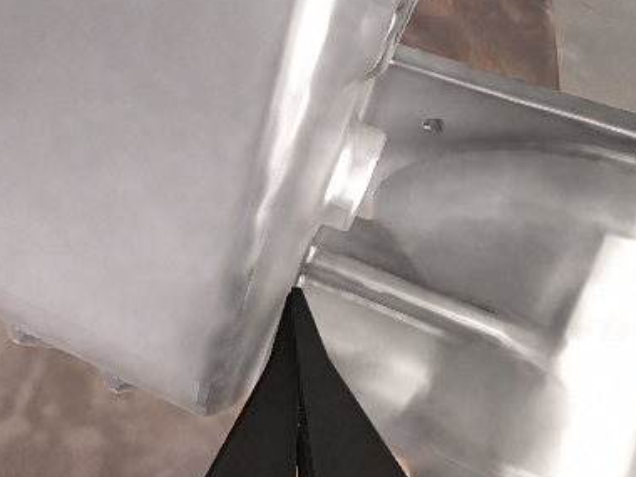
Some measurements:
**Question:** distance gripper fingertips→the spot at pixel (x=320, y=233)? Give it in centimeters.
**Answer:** 4.1 cm

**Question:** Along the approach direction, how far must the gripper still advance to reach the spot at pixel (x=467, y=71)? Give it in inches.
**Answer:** 2.4 in

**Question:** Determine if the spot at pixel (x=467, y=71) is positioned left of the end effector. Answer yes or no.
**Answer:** no

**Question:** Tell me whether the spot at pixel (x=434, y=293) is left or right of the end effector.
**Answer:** right

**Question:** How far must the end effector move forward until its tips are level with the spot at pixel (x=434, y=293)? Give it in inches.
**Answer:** 0.2 in

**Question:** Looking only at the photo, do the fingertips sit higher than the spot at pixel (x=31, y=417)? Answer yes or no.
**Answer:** yes

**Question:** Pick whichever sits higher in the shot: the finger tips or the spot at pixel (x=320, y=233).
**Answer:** the spot at pixel (x=320, y=233)

